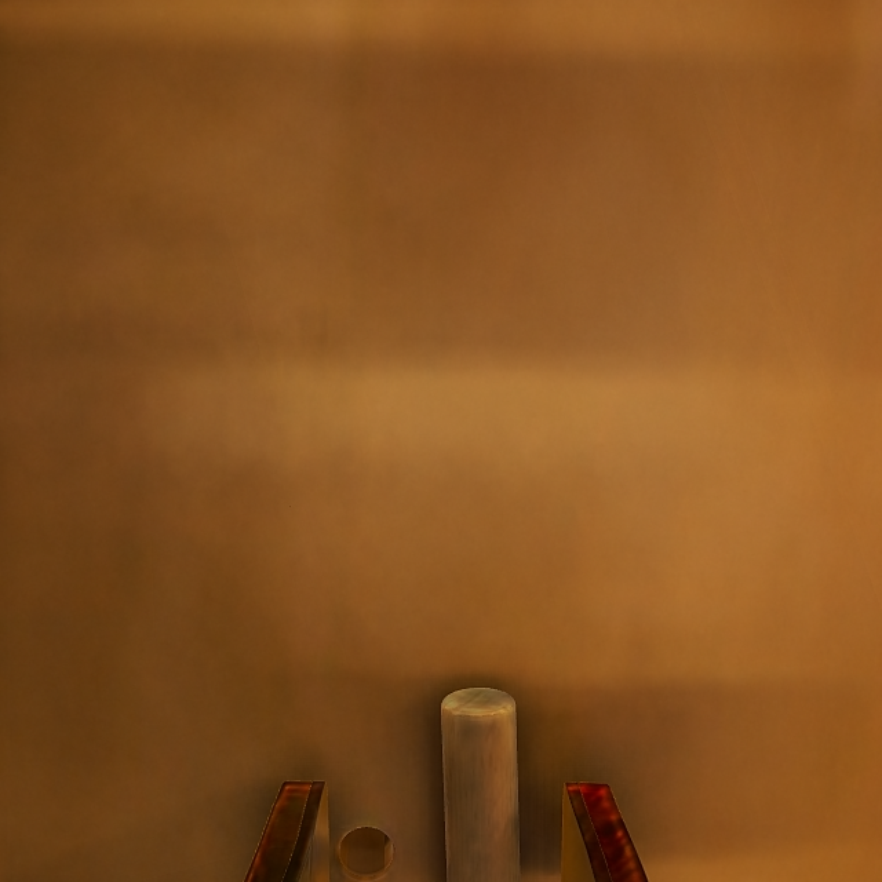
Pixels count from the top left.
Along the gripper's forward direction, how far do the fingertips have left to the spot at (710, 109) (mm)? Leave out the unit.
6

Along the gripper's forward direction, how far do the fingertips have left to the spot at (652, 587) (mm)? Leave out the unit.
6

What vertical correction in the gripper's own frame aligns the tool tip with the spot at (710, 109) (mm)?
112 up

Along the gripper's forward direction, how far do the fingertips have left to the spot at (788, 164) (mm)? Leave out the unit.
7

